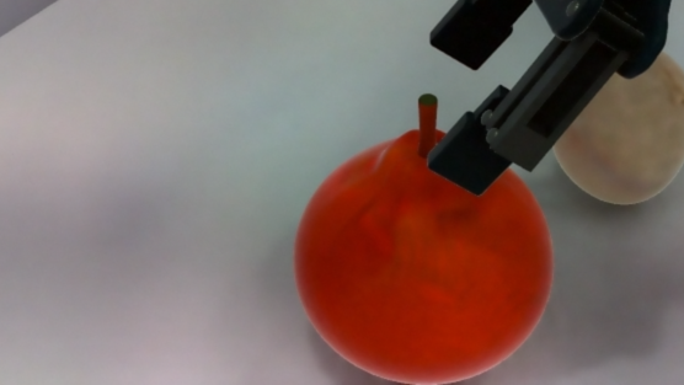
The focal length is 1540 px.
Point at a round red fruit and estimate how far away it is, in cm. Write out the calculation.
Pixel: (442, 255)
Endpoints: (333, 170), (514, 351)
Apparent size = sqrt((514 - 333)^2 + (351 - 170)^2) = 256 px
Actual size ≈ 8.0 cm
Distance = focal length * actual size / apparent size = 1540 * 8.0 / 256 = 48.1 cm
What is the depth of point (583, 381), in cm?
49.8
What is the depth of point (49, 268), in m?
0.543
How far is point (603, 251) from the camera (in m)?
0.548
